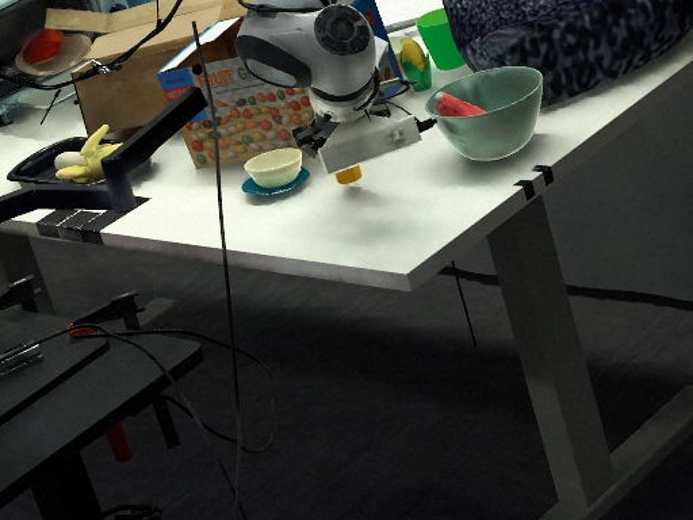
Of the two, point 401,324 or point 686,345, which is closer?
point 686,345

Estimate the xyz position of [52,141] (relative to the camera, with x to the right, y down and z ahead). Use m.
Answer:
(-0.483, -0.194, 3.622)

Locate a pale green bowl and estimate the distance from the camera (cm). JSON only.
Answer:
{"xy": [508, 102], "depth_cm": 309.4}

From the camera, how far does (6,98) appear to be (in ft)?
12.352

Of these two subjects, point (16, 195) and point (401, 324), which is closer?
point (16, 195)

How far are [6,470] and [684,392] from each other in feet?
4.567

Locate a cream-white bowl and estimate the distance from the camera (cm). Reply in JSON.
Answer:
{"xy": [272, 169], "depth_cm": 311.0}

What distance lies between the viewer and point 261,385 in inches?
172.10

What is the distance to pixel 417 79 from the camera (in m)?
3.341

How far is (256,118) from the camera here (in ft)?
10.585

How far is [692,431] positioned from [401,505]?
52.9 centimetres

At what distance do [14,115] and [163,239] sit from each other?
0.793m

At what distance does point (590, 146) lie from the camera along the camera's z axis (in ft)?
9.908

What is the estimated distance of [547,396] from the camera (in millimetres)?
3377

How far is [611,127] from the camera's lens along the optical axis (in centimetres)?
304.8

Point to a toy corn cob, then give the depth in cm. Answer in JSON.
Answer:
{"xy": [417, 71], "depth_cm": 333.3}

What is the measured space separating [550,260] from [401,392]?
92.6 cm

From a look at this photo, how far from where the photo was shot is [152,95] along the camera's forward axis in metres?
3.441

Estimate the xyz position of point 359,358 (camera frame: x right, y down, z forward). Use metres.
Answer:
(0.025, 0.194, 4.361)
